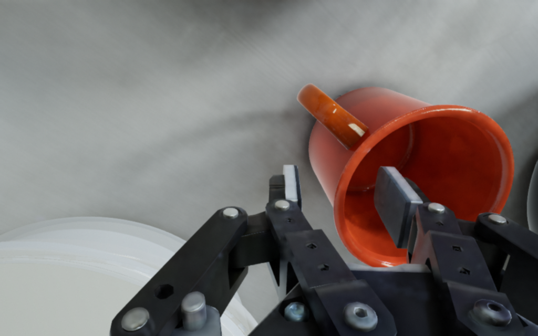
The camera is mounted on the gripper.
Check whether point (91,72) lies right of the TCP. no
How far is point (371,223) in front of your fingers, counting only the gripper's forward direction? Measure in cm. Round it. 3 centimetres
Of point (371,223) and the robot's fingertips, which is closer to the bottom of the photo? point (371,223)
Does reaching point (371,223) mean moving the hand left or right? right
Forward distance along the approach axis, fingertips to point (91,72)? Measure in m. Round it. 0.05 metres
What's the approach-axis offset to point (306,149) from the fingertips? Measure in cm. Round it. 7 centimetres
